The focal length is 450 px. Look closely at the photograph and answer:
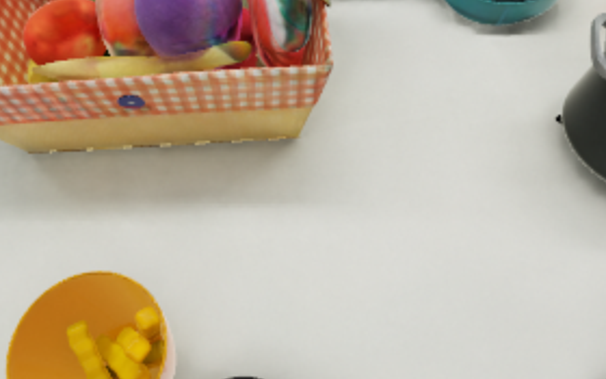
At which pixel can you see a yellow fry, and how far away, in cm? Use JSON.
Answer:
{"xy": [126, 373], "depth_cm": 23.5}

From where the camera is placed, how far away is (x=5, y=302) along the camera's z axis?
0.29 meters

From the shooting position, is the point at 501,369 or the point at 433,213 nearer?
the point at 501,369

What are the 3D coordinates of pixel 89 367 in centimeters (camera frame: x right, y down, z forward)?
(-12.0, 9.9, 24.0)

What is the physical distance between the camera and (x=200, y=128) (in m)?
0.33

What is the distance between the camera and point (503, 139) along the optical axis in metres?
0.36

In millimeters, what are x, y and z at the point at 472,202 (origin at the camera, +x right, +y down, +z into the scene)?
(119, 10, 336)

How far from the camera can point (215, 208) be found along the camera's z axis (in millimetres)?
329

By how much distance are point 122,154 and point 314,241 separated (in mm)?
168

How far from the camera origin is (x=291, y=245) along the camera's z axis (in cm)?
31.7

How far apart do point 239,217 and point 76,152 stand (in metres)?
0.15

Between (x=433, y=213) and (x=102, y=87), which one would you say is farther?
(x=433, y=213)

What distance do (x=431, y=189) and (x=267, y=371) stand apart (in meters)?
0.17

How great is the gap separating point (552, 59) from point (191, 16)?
0.30 meters

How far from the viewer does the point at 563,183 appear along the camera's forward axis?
345mm

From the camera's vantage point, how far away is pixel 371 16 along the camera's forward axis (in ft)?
1.38

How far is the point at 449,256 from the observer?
12.47 inches
